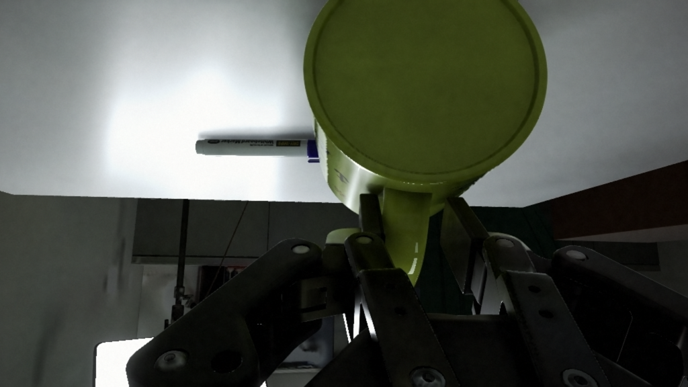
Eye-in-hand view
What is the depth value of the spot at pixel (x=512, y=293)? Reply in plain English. From the viewpoint of this photo, the spot at pixel (x=512, y=293) is 95 millimeters away.
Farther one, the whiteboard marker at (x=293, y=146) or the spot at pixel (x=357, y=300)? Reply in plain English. Between the whiteboard marker at (x=293, y=146) and the spot at pixel (x=357, y=300), the more distant from the lens is the whiteboard marker at (x=293, y=146).
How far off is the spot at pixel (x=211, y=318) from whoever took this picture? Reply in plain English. The spot at pixel (x=211, y=318) is at a depth of 90 millimeters.
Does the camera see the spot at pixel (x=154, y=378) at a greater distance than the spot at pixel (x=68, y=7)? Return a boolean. False
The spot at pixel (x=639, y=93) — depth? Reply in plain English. Looking through the camera, the spot at pixel (x=639, y=93) is about 263 millimeters away.
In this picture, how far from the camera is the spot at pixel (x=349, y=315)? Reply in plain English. The photo places the spot at pixel (x=349, y=315) at a depth of 127 millimeters.
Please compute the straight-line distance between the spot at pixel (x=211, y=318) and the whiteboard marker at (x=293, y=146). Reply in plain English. The distance separating the spot at pixel (x=211, y=318) and the whiteboard marker at (x=293, y=146) is roughly 265 millimeters.
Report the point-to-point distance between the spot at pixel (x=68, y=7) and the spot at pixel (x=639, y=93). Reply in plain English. Taking depth into account, the spot at pixel (x=68, y=7) and the spot at pixel (x=639, y=93) are 315 millimeters apart.
